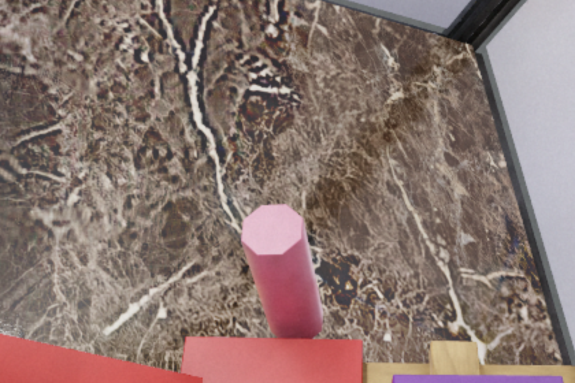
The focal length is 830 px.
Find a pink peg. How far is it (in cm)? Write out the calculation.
Position in the image: (285, 231)
Opposite edges: (253, 279), (313, 266)
Size in pixels = sqrt((313 - 253)**2 + (279 - 266)**2) = 61 px
Actual size ~ 1.3 cm
Distance = focal length * actual size / size in pixels = 830 * 1.3 / 61 = 17.7 cm
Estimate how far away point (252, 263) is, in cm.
16.5
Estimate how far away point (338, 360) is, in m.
0.178
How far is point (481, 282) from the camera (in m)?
0.695
